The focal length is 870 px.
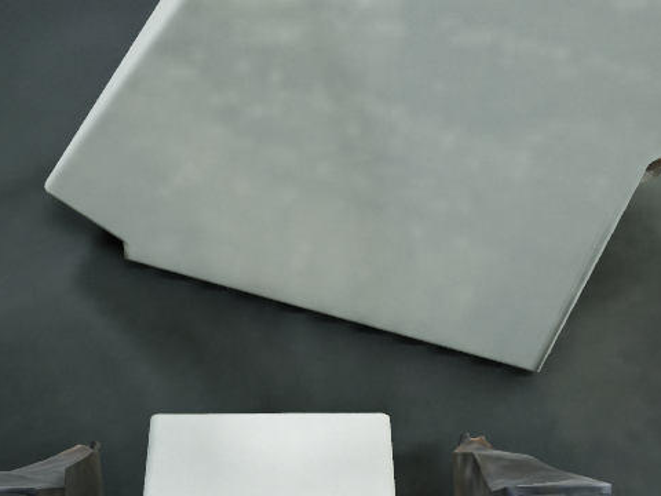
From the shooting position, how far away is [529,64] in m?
0.118

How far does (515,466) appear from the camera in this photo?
13.3cm

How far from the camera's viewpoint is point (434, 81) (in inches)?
4.93

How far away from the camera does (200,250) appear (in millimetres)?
178

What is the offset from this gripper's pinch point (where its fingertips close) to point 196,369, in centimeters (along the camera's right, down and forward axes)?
(-1.8, -1.1, 2.9)

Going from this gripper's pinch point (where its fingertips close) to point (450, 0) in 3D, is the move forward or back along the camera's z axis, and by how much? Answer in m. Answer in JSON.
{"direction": "back", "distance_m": 0.036}

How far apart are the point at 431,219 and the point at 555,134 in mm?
30

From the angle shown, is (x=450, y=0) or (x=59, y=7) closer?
(x=450, y=0)

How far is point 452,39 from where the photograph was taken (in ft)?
0.389

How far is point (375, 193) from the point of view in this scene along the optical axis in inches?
5.84

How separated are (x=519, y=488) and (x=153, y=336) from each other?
0.301 feet

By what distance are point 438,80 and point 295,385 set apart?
0.078 m

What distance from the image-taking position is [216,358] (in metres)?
0.181

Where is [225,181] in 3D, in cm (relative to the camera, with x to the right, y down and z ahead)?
(-1.9, -1.2, 15.7)

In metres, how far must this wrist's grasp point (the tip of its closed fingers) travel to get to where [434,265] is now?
0.045

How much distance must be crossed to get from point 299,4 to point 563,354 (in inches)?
3.97

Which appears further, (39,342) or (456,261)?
(39,342)

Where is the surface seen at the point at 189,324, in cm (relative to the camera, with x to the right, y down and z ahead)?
(-3.0, 1.6, 18.5)

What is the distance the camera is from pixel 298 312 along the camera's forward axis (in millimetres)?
188

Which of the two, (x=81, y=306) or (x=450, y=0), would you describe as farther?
(x=81, y=306)

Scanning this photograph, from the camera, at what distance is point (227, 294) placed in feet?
0.624

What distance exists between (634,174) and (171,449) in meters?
0.080

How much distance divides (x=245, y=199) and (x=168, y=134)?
0.019 m

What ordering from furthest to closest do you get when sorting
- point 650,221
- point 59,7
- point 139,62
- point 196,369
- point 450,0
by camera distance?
point 59,7, point 650,221, point 196,369, point 139,62, point 450,0

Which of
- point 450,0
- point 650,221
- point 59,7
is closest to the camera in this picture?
point 450,0

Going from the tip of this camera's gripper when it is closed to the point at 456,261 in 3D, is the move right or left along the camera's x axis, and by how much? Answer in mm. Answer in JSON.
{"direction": "right", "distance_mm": 32}

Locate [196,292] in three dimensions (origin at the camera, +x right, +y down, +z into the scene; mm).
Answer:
(-30, 10, 190)
